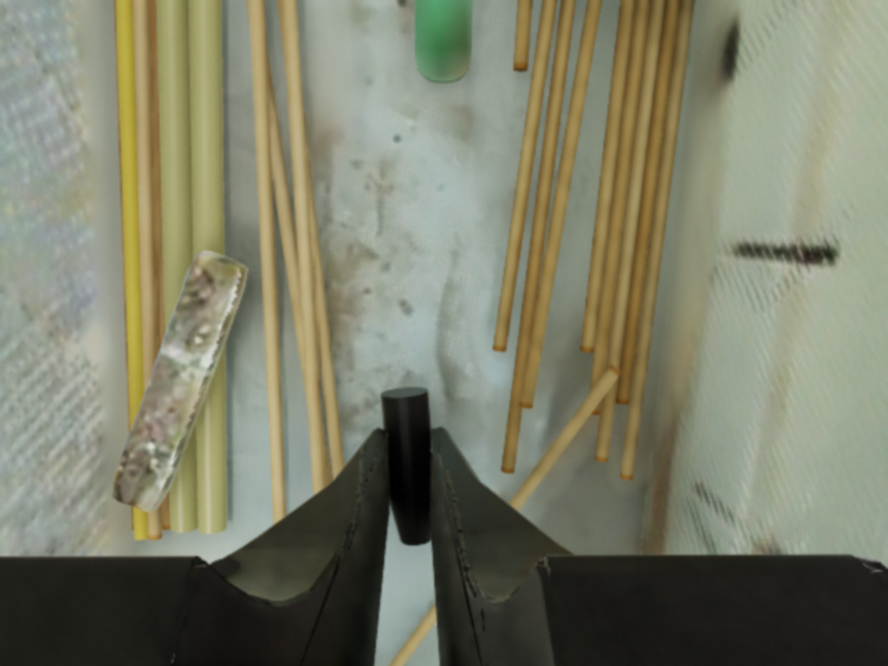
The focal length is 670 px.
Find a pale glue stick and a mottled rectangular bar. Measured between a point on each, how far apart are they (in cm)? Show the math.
Pale glue stick: pixel (207, 164), depth ≈ 15.2 cm
Mottled rectangular bar: pixel (199, 353), depth ≈ 14.9 cm
Gap in the image plane ≈ 4.3 cm
Depth gap = 15.2 - 14.9 = 0.3 cm
Straight-line distance = √(gap in the image plane² + depth gap²) = √(4.3² + 0.3²) = 4.3 cm
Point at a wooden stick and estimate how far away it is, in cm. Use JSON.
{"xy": [545, 33], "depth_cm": 15.1}
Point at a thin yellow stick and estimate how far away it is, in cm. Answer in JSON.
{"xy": [122, 33], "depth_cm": 14.9}
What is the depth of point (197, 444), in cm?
16.3
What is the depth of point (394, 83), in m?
0.16
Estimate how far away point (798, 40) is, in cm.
11.3
